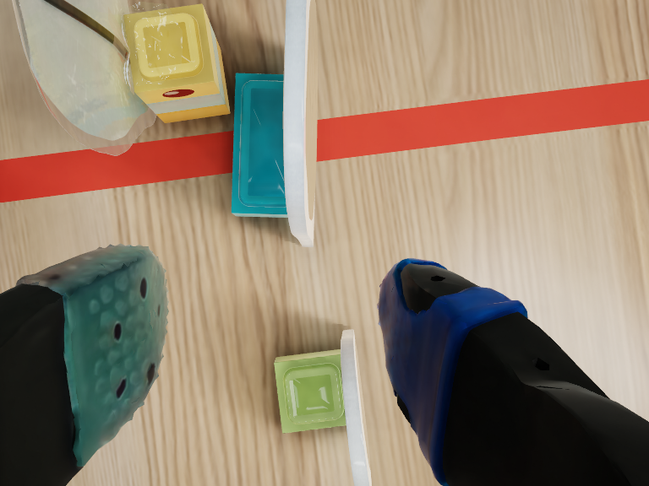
What depth would a depth sensor at the camera report for the small maple leaf card near 335,380? Reply in plain English. -> Close to 30.5 cm.
Estimate depth: the fern-like leaf card near 289,105. Reply in plain English. -> 18.1 cm.
Of point 368,38 and the translucent leaf card near 148,75, which lies nearer to the camera? Reply in plain English. -> The translucent leaf card near 148,75, I think.
From the camera's point of view, is point 529,393 or point 493,23 farther away? Reply in plain English. -> My answer is point 493,23.
